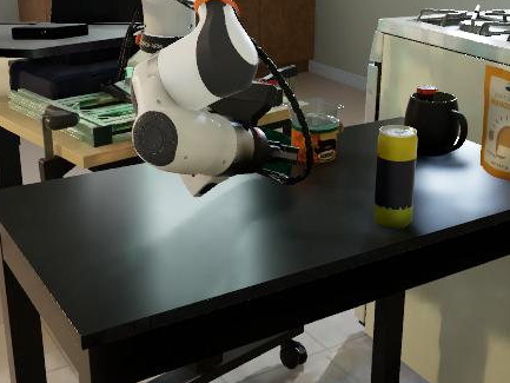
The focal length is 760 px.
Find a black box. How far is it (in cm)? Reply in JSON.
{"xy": [53, 33], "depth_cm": 178.3}
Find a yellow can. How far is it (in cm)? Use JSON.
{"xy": [399, 180], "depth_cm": 110.6}
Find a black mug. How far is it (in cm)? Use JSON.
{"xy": [441, 131], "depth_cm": 142.1}
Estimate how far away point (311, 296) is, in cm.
104.6
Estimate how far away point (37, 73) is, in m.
1.762
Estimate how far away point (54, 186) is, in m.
1.270
